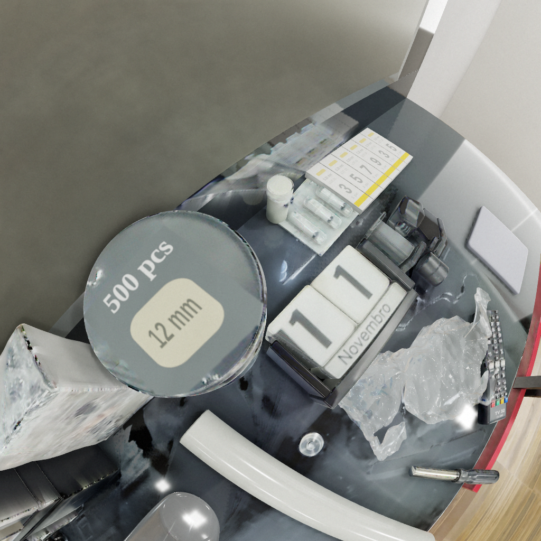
Prompt: Work out how far the crumpled clear plastic wrap @ (x=437, y=354) is from the camera's viewpoint. [cm]
Response: 24.9 centimeters

Prompt: the depth at the dark grey holder @ (x=428, y=256)? [cm]
Response: 28.5 centimeters

Prompt: between the spot at pixel (x=260, y=400) and the spot at pixel (x=12, y=159) which is further from camera
Response: The spot at pixel (x=260, y=400)

Prompt: Can you tell how far the spot at pixel (x=263, y=259) is from the camera? [cm]
Response: 30.6 centimeters

Prompt: So how far away from us is the spot at pixel (x=474, y=237) in this picture? [cm]
Response: 33.1 centimeters

